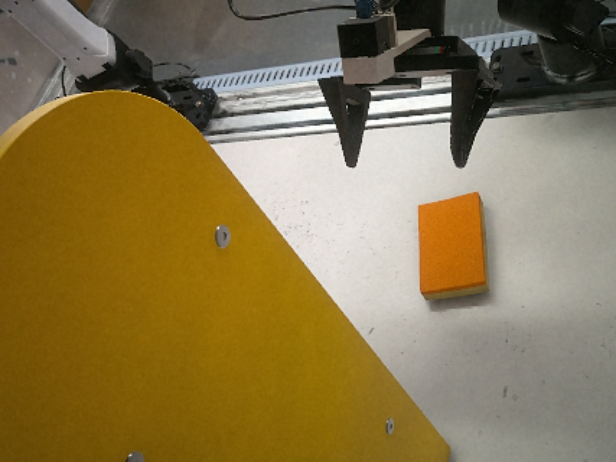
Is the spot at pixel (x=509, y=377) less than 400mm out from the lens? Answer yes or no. no
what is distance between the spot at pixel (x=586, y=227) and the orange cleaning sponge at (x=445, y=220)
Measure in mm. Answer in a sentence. Measured in 3D, the distance from the spot at pixel (x=586, y=227) to the orange cleaning sponge at (x=445, y=220) is 142mm.
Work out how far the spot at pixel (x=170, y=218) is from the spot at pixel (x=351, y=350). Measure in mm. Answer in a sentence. The estimated distance from the spot at pixel (x=351, y=350) to the spot at pixel (x=170, y=218) is 216mm.
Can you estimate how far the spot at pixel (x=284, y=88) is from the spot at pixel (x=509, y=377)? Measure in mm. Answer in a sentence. From the spot at pixel (x=509, y=377) to the spot at pixel (x=284, y=88) it is 553mm.
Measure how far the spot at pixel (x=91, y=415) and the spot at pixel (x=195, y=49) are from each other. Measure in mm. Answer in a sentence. The vector from the spot at pixel (x=91, y=415) to the spot at pixel (x=195, y=49) has a length of 1033mm.
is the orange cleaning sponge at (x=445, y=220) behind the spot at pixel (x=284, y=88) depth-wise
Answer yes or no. no
